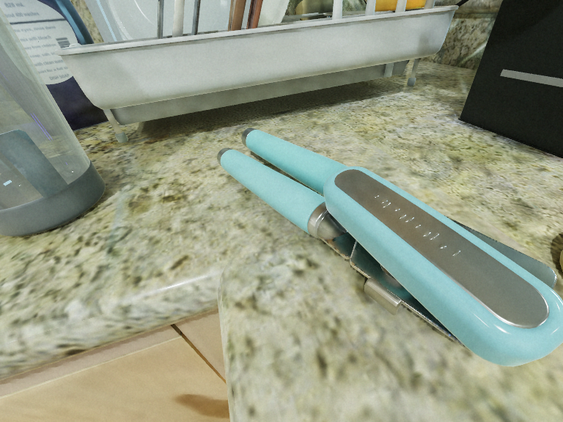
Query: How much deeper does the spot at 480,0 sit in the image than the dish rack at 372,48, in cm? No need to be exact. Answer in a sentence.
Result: Along the optical axis, the spot at 480,0 is offset behind the dish rack at 372,48 by 11 cm.
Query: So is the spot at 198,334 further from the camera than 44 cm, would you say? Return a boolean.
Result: False
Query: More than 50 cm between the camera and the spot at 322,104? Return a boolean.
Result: False
